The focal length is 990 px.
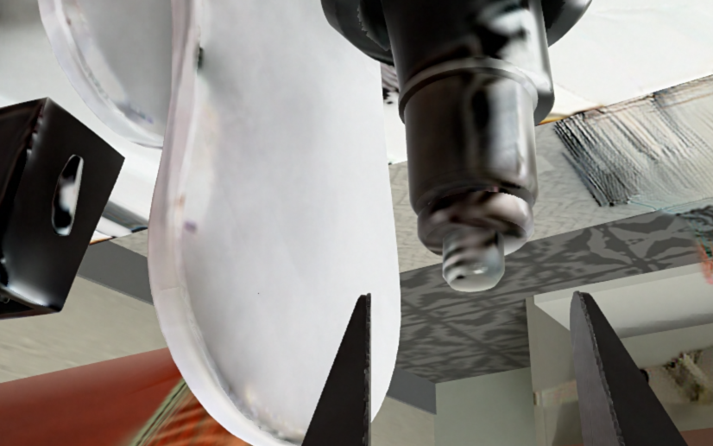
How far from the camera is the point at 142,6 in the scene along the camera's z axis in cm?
17.9

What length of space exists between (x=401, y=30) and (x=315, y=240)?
0.123 feet

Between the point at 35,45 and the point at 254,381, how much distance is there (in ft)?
0.42

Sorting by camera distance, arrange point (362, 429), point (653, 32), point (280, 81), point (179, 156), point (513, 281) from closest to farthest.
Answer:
point (362, 429)
point (179, 156)
point (280, 81)
point (653, 32)
point (513, 281)

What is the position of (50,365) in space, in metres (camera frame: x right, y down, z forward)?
(-0.443, 0.205, 1.453)

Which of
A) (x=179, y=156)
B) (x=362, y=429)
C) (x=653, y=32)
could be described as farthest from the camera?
(x=653, y=32)

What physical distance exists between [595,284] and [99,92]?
1684 millimetres

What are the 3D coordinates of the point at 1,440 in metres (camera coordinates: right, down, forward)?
(-0.155, 0.094, 0.438)

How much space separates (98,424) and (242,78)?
11.31 inches

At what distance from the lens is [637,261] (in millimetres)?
1685

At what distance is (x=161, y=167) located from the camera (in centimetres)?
13.9

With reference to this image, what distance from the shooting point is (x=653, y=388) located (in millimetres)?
1949

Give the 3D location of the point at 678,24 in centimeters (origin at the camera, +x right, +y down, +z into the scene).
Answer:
(7.3, -4.5, 22.2)

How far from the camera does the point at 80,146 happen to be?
183 mm

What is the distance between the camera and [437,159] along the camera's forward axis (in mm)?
131

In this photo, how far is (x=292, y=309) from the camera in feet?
0.50

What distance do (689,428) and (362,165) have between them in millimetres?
1863

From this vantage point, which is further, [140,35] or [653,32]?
[653,32]

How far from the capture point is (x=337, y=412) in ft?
0.35

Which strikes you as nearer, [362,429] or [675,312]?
[362,429]

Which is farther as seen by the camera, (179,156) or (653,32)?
(653,32)

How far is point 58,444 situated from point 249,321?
0.29m

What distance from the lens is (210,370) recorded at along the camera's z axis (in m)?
0.14
